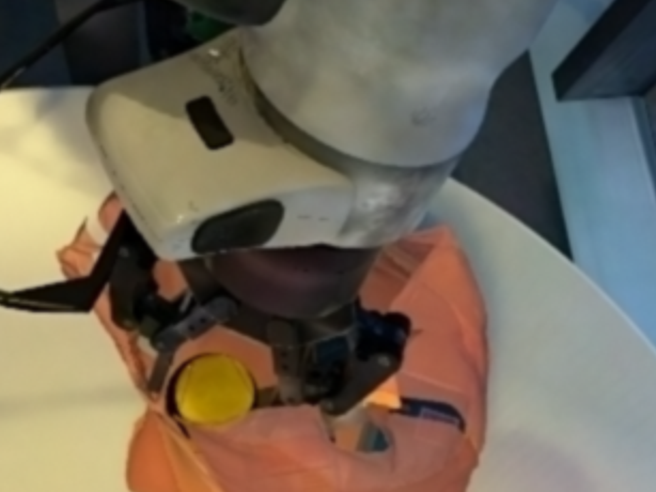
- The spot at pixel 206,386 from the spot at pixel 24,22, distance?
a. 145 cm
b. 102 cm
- a. 145 cm
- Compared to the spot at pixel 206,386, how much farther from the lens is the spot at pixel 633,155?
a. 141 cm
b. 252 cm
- a. 141 cm
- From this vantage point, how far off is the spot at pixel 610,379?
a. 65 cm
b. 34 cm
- a. 65 cm
